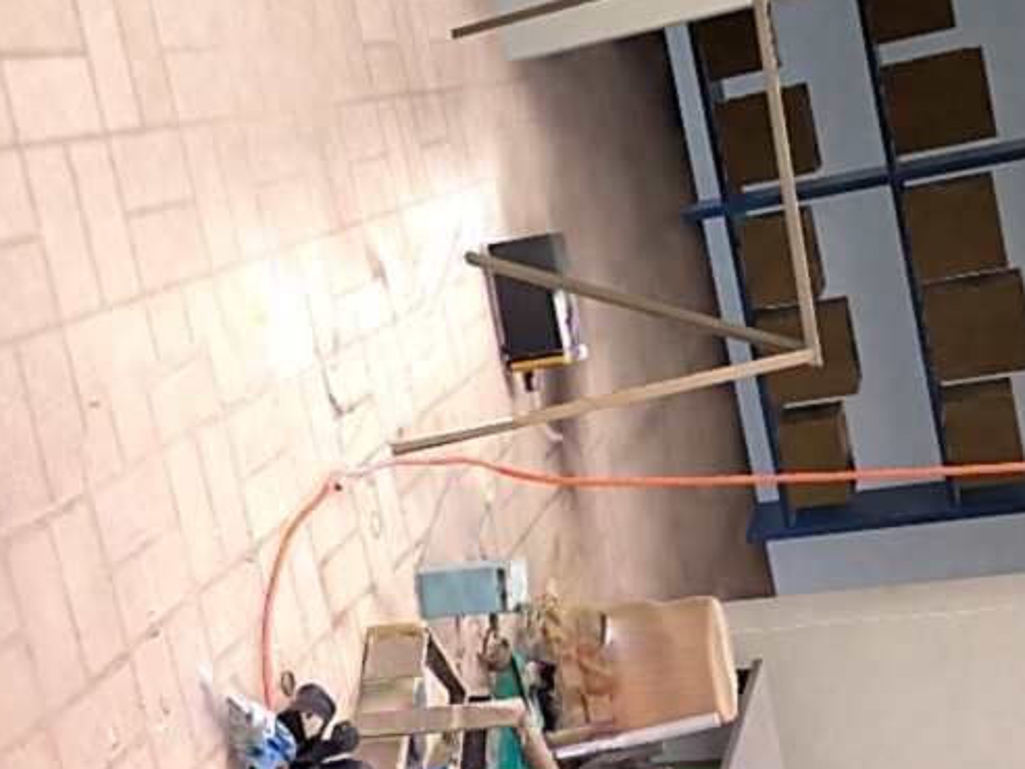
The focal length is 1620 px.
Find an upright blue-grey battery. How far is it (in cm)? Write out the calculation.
Pixel: (459, 580)
Edge pixels: (418, 593), (526, 583)
Size in pixels = sqrt((526 - 418)^2 + (593 - 583)^2) = 108 px
True size ≈ 20.7 cm
Depth = focal length * true size / size in pixels = 1620 * 20.7 / 108 = 310.5 cm
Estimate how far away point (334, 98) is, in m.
2.960
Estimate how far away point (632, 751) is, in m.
3.461
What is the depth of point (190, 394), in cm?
225.5
